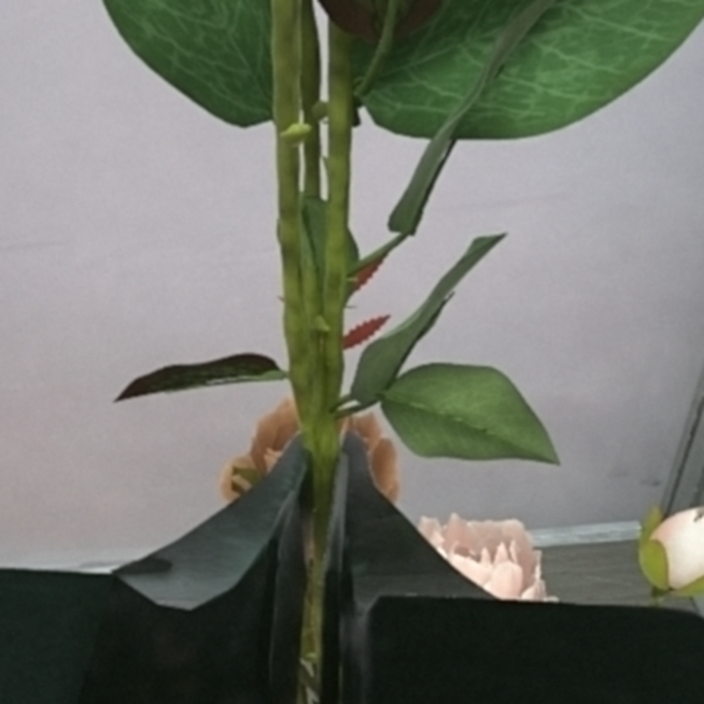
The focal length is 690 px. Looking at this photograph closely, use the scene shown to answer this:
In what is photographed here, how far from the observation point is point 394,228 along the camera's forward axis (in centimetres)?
10.6

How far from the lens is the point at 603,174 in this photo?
0.50 m

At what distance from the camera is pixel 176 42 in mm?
87

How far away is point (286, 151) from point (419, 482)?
0.61m

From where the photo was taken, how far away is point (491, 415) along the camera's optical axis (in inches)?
4.82

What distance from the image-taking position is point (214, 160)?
0.47 metres

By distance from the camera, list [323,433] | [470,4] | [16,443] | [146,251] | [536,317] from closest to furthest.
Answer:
[470,4] < [323,433] < [146,251] < [536,317] < [16,443]

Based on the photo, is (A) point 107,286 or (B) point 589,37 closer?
(B) point 589,37

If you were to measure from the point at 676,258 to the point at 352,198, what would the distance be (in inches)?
9.87

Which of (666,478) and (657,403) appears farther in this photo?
(666,478)

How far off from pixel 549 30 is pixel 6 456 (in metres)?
0.65

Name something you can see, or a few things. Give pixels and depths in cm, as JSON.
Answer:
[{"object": "cream rose stem", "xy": [485, 27], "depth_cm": 9.5}]

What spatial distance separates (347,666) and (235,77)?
0.242 ft

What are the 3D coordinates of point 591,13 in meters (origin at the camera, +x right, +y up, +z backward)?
(0.030, 0.043, -0.093)

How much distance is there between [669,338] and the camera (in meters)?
0.59

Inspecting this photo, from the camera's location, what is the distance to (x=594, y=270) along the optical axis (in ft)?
1.78

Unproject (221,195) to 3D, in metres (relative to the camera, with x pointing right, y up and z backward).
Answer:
(-0.092, 0.109, -0.489)

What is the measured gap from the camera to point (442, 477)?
2.202 ft
